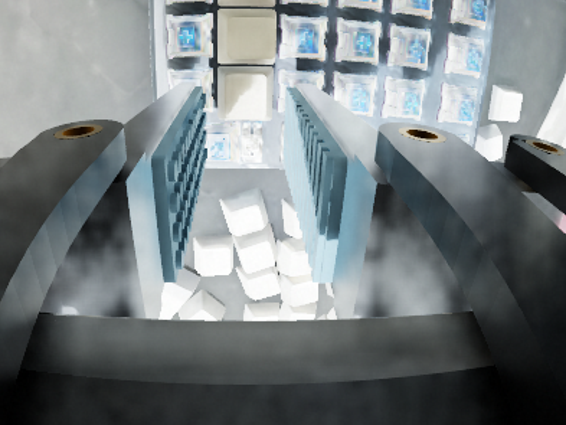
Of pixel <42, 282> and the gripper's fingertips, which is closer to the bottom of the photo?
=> pixel <42, 282>
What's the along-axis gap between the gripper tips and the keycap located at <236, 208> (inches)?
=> around 1.8 in
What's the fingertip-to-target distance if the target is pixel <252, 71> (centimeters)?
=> around 2.3 cm
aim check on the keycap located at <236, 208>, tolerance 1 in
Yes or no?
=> no
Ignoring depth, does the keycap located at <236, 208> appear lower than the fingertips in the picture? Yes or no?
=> yes
